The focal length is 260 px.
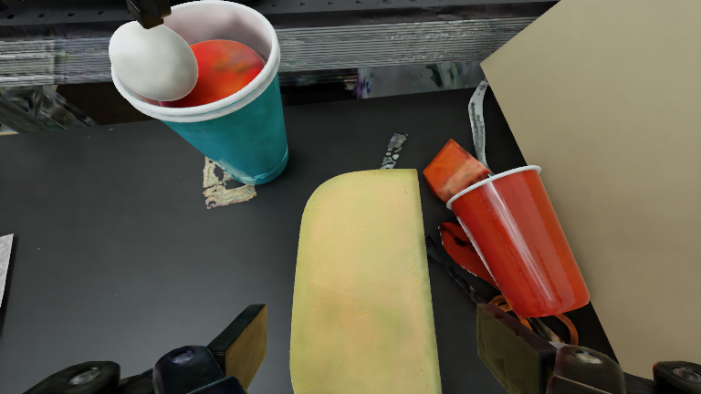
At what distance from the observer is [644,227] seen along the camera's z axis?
0.171 meters

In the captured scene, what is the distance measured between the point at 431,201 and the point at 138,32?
235mm

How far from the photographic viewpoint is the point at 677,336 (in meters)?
0.153

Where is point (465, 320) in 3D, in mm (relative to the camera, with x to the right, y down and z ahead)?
(91, 99, 211)

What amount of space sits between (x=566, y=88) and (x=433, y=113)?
0.115 metres

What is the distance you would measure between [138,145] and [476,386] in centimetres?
37.8

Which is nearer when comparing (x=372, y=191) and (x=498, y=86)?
(x=372, y=191)

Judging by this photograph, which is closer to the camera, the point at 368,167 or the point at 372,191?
the point at 372,191

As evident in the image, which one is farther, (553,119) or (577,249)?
(553,119)

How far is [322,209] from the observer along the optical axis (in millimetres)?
166

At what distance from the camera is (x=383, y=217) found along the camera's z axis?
0.532ft

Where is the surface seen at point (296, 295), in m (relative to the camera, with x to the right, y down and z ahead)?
(-0.031, 0.056, 0.150)

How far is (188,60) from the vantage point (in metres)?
0.144

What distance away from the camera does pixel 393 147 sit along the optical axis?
0.277 meters

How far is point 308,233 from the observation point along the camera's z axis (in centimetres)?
16.2

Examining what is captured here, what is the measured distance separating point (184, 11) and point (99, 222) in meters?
0.201

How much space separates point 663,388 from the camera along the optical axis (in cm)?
6.1
